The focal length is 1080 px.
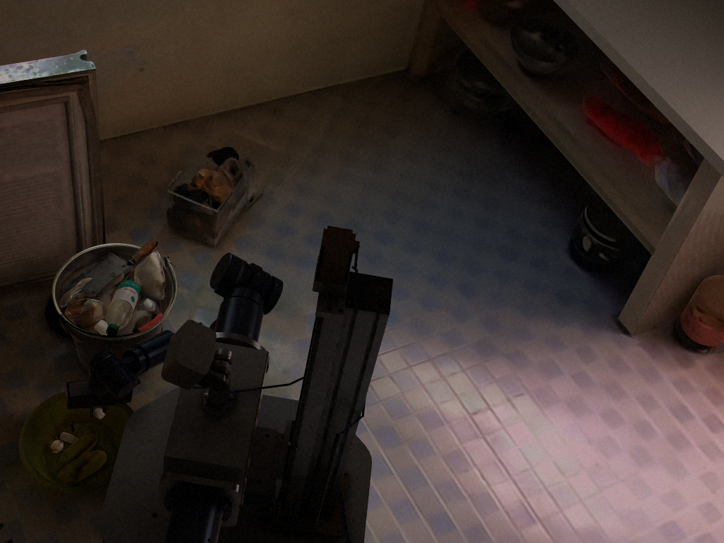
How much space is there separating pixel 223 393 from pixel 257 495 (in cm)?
32.9

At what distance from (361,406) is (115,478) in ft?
2.29

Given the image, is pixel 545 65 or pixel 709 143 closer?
pixel 709 143

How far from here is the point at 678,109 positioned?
2991 millimetres

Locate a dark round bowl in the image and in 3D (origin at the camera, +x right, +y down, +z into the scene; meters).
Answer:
(542,52), at (0.635, -0.769, 3.782)

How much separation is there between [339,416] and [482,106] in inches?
85.67

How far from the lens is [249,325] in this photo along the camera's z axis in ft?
7.95

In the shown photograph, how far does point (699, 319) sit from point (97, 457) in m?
1.88

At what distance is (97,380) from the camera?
261.6 cm

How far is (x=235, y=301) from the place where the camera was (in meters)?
2.45

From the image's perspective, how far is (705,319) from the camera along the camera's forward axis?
3.38 m

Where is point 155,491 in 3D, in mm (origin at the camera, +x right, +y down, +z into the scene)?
(-471, 503, 2457)

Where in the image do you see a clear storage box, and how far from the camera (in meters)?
[195,219], 3.383 meters

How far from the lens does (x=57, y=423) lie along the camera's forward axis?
2.92 metres

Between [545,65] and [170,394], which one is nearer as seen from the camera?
[170,394]

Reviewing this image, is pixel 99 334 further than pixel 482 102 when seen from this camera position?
No

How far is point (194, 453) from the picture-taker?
6.996ft

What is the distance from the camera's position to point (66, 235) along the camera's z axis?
305.0 centimetres

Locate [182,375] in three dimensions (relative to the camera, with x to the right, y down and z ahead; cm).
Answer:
(-34.4, 20.0, 206.3)
